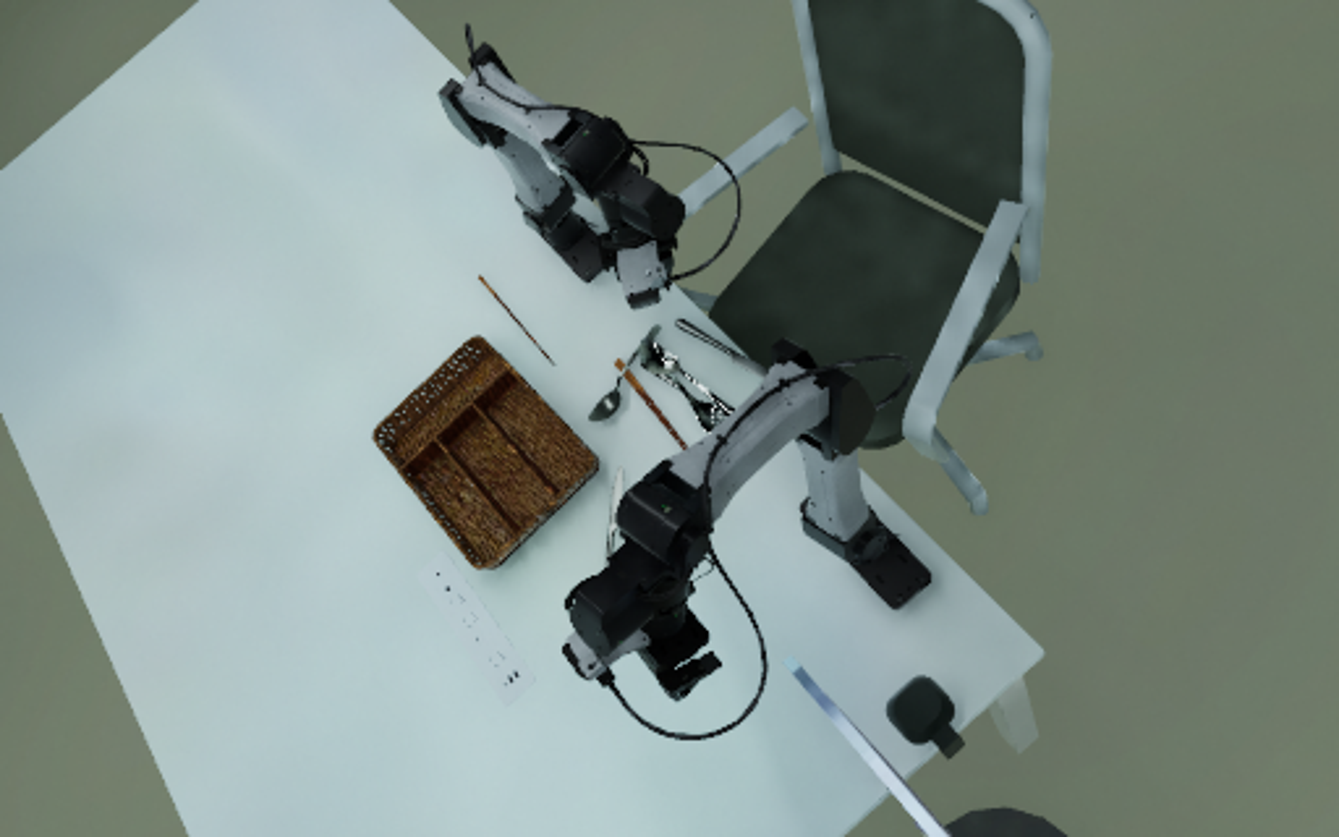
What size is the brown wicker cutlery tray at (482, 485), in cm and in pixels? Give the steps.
Actual span ≈ 24.7 cm
Opposite edges: (425, 507), (541, 397)
Span in pixels = √((541 − 425)² + (507 − 397)²) = 160 px
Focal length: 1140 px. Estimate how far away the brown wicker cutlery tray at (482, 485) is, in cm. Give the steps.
Depth = focal length × actual span ÷ span in pixels = 1140 × 24.7 ÷ 160 = 176.0 cm
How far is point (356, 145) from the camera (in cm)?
218.6
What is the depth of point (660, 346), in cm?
176.8
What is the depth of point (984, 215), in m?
1.927
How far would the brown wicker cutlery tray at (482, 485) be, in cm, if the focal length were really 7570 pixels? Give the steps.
Depth = focal length × actual span ÷ span in pixels = 7570 × 24.7 ÷ 160 = 1168.6 cm
